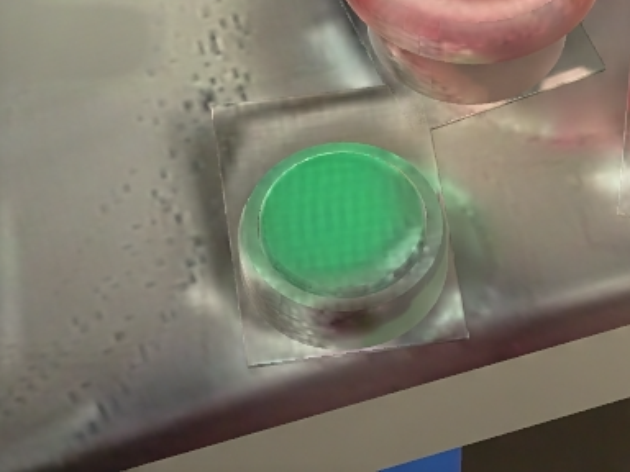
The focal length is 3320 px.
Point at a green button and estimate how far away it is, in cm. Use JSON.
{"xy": [365, 202], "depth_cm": 46.3}
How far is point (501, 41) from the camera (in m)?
0.466
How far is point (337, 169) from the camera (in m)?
0.466
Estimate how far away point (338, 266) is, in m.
0.457
